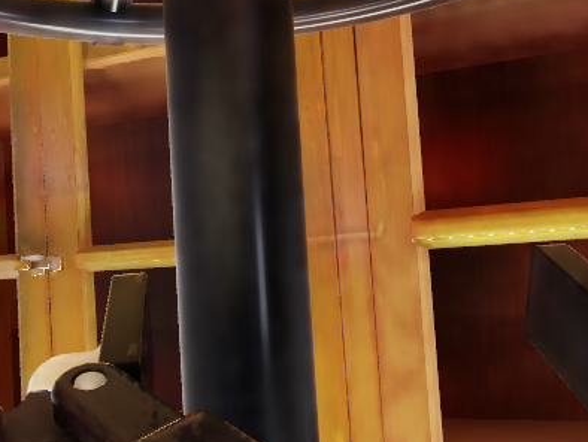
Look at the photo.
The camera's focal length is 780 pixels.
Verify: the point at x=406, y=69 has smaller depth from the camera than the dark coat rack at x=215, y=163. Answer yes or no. no
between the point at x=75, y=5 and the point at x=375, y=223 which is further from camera point at x=375, y=223
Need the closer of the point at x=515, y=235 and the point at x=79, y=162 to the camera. point at x=515, y=235
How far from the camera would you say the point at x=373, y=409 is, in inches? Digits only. 37.5
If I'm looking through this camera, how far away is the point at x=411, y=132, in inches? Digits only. 37.6
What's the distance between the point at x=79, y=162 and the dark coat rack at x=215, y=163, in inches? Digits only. 37.0
